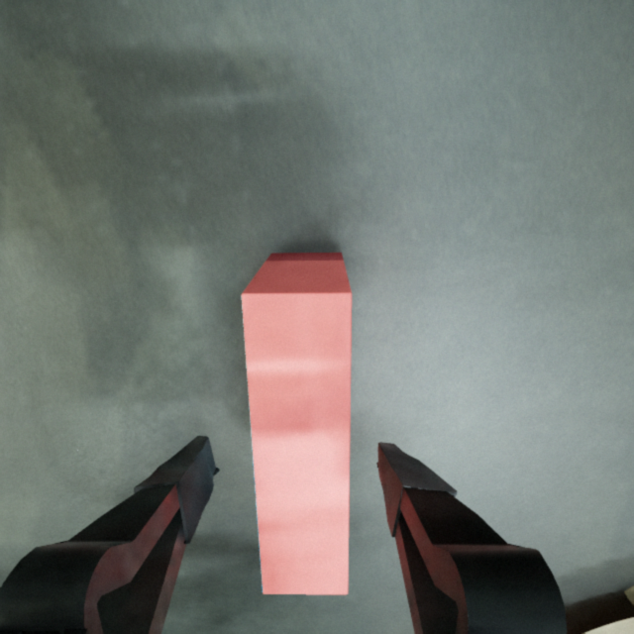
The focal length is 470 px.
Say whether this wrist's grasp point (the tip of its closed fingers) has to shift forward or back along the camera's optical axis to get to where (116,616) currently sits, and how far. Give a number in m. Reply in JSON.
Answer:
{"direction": "back", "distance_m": 0.045}

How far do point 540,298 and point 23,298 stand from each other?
24.4 centimetres

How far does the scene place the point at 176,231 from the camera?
0.211m

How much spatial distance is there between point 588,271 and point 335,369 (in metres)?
0.146

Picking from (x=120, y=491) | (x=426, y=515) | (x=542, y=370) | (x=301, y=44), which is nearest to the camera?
(x=426, y=515)

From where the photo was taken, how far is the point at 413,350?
23.2 centimetres

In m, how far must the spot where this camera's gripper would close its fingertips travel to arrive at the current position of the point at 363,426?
0.080

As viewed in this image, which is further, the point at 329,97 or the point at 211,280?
the point at 211,280

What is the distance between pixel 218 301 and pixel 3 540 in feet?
0.648

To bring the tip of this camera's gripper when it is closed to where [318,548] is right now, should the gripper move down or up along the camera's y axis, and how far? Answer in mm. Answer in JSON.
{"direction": "down", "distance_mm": 34}

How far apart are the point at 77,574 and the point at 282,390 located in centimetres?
7.1

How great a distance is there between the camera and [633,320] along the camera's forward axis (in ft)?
0.747

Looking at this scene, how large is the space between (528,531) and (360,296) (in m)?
0.176

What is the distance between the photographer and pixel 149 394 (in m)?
0.239

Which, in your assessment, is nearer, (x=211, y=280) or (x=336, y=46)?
(x=336, y=46)

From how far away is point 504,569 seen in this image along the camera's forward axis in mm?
98

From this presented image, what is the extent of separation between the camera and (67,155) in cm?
19.9

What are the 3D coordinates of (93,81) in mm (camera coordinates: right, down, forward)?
(-90, -95, 190)

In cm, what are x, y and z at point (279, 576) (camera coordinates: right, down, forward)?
(-1.4, 9.7, 17.6)

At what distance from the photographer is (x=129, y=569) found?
11.4cm

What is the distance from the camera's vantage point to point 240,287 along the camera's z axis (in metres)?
0.220

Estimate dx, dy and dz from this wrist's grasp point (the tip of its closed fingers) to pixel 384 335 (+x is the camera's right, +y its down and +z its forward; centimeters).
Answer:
(4.0, -4.1, 5.6)

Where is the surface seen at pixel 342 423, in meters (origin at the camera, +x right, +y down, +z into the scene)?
(0.008, 0.034, 0.152)

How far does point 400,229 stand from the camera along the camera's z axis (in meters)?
0.211

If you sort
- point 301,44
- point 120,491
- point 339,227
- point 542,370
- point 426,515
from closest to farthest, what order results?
point 426,515 < point 301,44 < point 339,227 < point 542,370 < point 120,491

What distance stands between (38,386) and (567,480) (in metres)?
0.285
